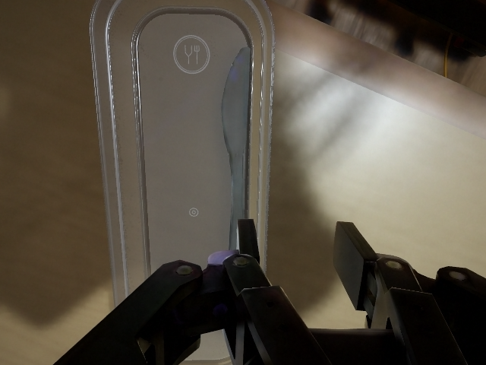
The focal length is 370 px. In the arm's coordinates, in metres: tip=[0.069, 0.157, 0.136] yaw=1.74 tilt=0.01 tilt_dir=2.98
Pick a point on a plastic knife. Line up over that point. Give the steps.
Plastic knife: at (230, 122)
Going straight down, the gripper lands at: (273, 191)
Error right in the picture ≈ -0.030 m
Error up in the picture ≈ 0.046 m
Picture right, in the arm's axes = (cos(yaw), sin(yaw)) = (cos(1.74), sin(1.74)) = (-0.168, 0.986)
Picture up, in the arm's axes = (-sin(yaw), cos(yaw)) = (-0.986, -0.168)
Move = error right · picture right + error up · picture up = -0.030 · (-0.168, 0.986) + 0.046 · (-0.986, -0.168) = (-0.040, -0.037) m
Target = tip + move = (0.069, 0.157) + (-0.040, -0.037) = (0.029, 0.120) m
Length of the move = √((-0.040)² + (-0.037)²) = 0.054 m
Already lined up (within 0.02 m)? 0.054 ≥ 0.02, so no
